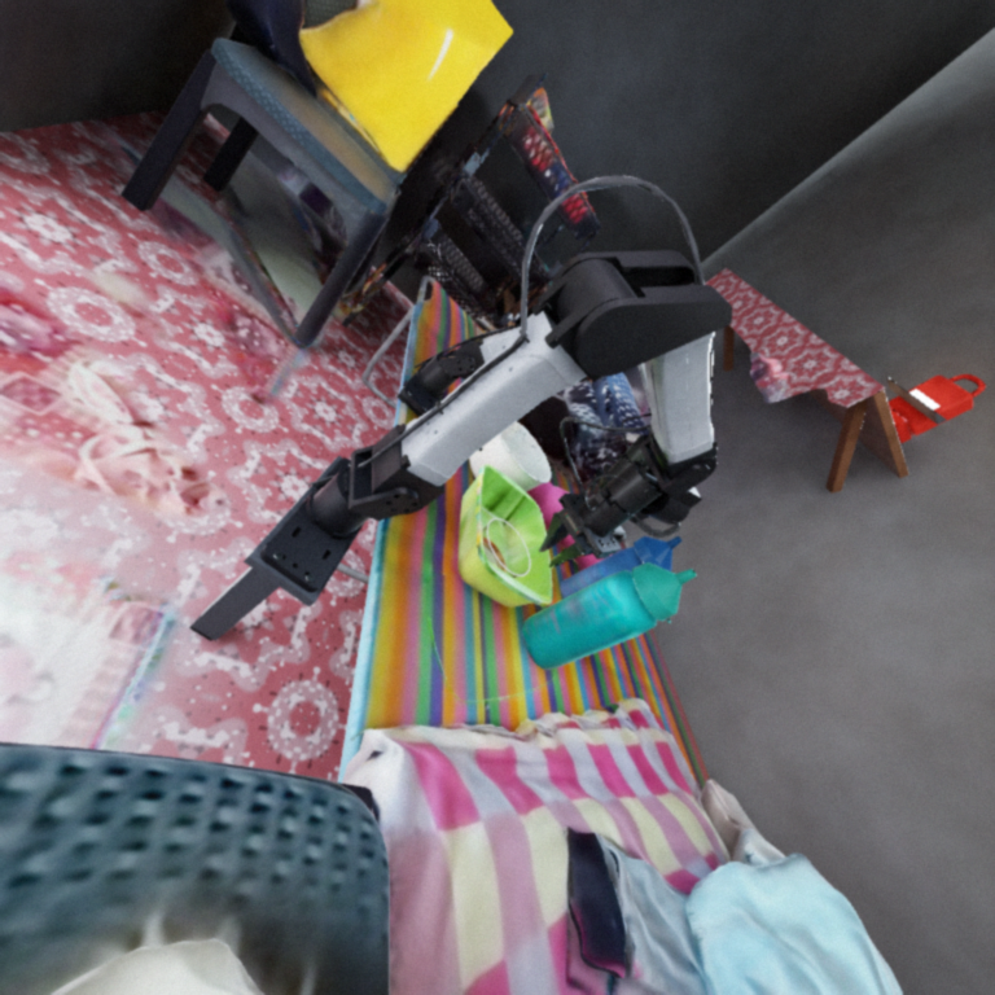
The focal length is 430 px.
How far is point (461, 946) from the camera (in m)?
0.32
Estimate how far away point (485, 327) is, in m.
1.48
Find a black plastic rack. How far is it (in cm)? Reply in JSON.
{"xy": [524, 143], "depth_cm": 114.6}
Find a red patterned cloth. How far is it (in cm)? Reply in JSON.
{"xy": [779, 355], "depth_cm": 103.9}
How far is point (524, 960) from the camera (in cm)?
36.2
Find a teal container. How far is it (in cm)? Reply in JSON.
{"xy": [612, 606], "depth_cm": 61.9}
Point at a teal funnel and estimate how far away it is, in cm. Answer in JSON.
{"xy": [657, 590], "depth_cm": 59.6}
